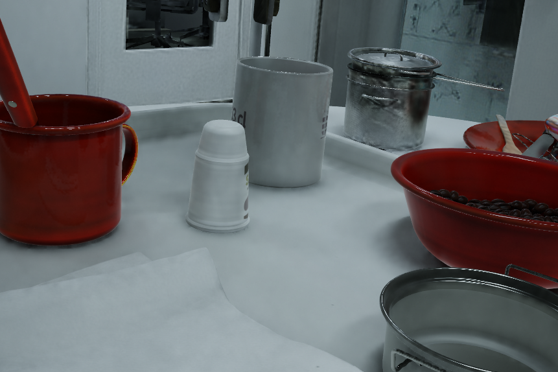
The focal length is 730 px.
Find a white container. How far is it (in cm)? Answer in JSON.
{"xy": [208, 207], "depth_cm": 49.1}
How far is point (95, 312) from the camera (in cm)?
32.4
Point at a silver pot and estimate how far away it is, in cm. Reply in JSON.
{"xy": [536, 354], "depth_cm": 36.5}
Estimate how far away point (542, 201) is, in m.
0.534
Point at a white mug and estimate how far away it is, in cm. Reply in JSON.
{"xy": [282, 128], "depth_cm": 58.2}
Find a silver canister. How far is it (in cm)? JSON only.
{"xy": [364, 118], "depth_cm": 75.7}
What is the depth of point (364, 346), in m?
0.370
